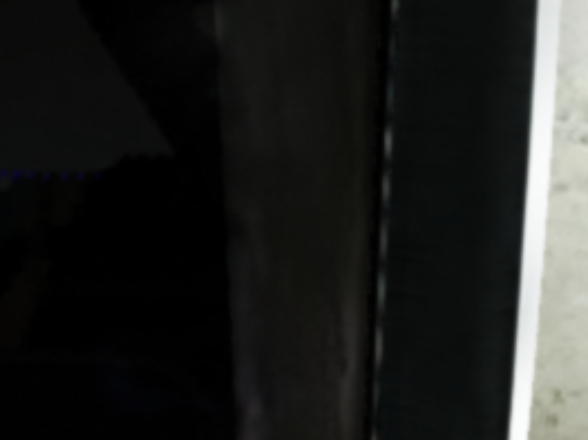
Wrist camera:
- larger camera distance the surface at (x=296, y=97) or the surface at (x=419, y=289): The surface at (x=296, y=97)
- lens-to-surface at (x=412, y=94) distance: 119 mm
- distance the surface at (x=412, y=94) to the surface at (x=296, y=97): 36 mm
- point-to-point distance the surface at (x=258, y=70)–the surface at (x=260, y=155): 12 mm
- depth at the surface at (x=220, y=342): 173 mm
